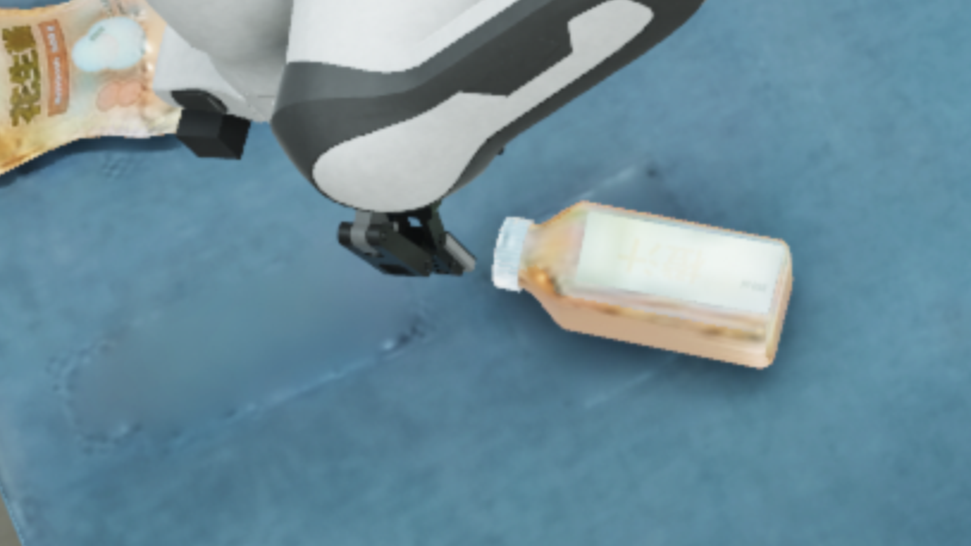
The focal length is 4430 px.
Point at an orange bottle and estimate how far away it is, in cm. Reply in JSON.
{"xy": [652, 258], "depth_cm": 238.9}
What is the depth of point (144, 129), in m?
2.470
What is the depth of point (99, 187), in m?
2.477
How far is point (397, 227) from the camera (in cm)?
224.5
